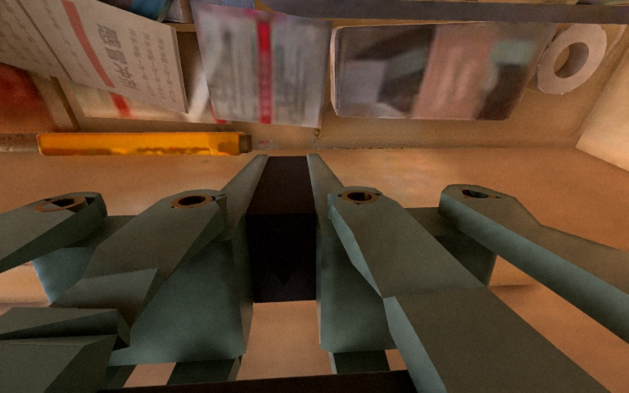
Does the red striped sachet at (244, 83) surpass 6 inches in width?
Nope.
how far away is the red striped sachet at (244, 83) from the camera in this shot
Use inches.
6.7
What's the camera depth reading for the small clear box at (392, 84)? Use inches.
6.1
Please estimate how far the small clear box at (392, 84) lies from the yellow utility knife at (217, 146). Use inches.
4.4
